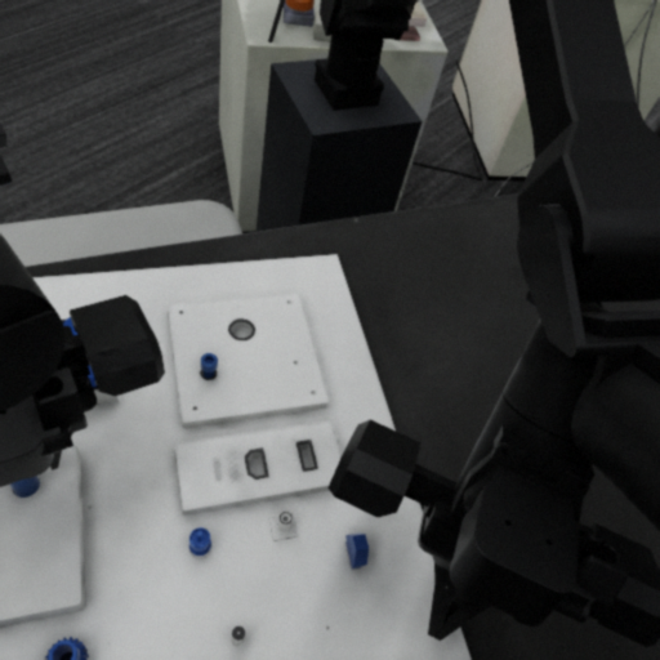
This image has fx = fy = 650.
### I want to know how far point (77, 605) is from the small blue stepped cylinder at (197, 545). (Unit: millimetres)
Looks like 76 mm.

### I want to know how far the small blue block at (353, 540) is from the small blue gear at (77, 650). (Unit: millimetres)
They're about 173 mm apart.

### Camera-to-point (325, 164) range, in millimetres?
763 mm or so.

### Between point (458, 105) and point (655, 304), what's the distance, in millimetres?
1633 mm

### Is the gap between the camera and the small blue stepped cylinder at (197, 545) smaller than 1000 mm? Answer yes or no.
yes

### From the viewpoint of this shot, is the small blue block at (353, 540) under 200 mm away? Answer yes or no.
no

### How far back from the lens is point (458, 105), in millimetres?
Somewhere near 2112 mm.

